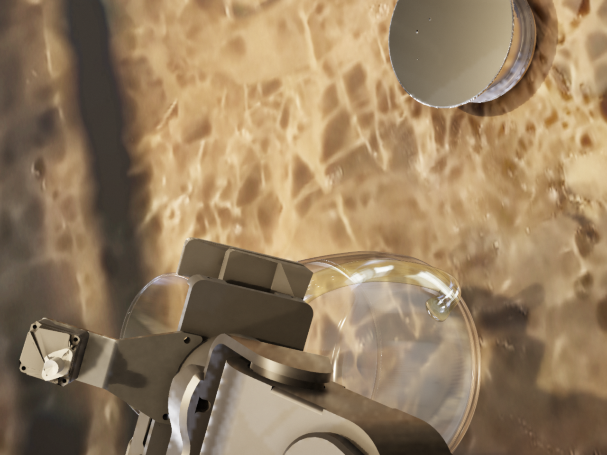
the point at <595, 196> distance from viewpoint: 1.000 m
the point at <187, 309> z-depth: 0.871 m
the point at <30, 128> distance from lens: 1.330 m
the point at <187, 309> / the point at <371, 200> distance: 0.263 m
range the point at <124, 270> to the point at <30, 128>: 0.155 m
